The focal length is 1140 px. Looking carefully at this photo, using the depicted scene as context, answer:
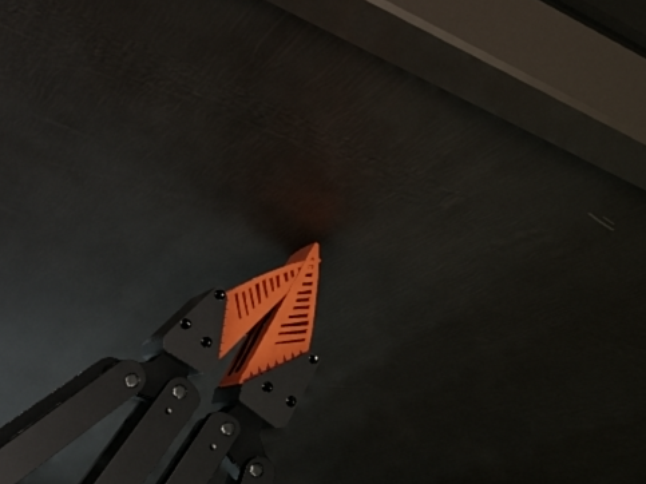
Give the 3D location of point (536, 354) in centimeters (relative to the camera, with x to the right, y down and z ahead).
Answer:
(9.2, 4.9, 48.9)

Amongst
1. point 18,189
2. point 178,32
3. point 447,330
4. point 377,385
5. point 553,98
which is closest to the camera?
point 553,98

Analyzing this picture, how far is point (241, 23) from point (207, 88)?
1.54 inches

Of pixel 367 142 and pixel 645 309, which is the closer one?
pixel 367 142

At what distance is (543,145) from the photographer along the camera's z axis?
13.45 inches

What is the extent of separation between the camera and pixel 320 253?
44.3 cm

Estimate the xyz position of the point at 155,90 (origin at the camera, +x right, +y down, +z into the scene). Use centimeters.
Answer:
(-5.3, -4.8, 35.9)

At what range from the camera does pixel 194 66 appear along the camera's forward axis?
1.123 feet

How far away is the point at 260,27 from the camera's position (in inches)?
12.51

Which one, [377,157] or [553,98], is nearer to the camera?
[553,98]

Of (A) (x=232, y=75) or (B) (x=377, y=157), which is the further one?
(B) (x=377, y=157)

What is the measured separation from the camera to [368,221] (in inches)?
16.13

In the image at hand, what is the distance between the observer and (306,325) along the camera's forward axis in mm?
422

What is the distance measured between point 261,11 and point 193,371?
0.483 ft

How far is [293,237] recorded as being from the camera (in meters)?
0.43

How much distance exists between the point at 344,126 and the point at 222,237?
10.9cm

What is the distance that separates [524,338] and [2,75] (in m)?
0.24

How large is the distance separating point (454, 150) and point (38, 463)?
171 mm

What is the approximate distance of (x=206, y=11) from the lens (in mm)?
316

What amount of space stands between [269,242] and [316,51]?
0.439 ft

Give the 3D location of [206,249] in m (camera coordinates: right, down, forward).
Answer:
(-0.047, 0.003, 0.462)

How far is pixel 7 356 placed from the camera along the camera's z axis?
0.66m

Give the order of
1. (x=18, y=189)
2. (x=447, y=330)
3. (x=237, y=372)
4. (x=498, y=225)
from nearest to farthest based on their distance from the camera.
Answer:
(x=498, y=225), (x=237, y=372), (x=18, y=189), (x=447, y=330)
